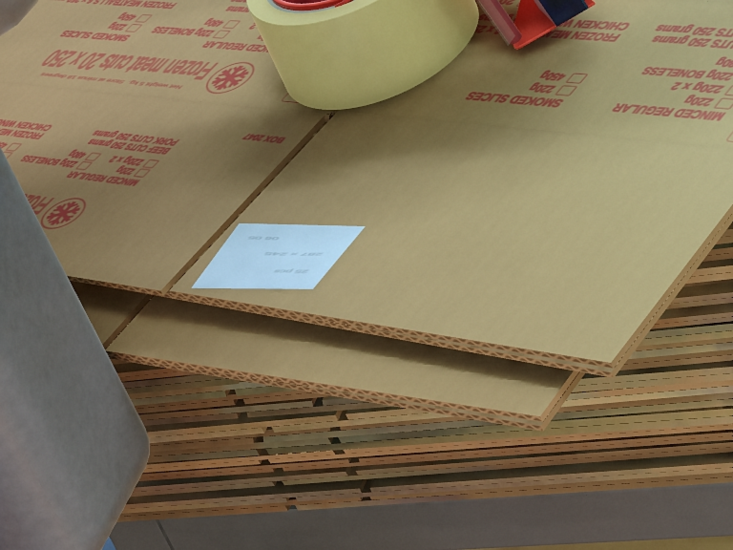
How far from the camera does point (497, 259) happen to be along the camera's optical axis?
1.068 metres

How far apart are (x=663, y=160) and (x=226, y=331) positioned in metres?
0.205

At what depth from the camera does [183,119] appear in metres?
1.261

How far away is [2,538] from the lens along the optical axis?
111.5 cm

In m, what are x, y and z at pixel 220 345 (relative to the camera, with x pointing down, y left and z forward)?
(0.030, 0.063, 1.129)

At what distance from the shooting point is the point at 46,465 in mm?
1095

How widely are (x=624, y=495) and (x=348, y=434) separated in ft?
0.733

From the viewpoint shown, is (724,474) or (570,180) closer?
(570,180)

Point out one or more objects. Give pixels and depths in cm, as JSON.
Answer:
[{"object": "white paper label", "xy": [261, 243], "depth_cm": 114.5}]

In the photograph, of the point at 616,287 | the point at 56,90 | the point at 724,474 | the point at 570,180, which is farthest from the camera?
the point at 56,90

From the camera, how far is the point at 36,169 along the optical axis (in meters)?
1.278

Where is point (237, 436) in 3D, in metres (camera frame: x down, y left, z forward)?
(0.078, 0.062, 1.254)

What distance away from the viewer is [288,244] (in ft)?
3.725

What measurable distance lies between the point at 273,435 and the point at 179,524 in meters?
0.302

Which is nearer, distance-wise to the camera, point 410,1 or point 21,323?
point 21,323

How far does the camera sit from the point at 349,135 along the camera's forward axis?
3.906ft

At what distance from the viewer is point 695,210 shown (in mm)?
1042

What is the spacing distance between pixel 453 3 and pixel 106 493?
0.912 ft
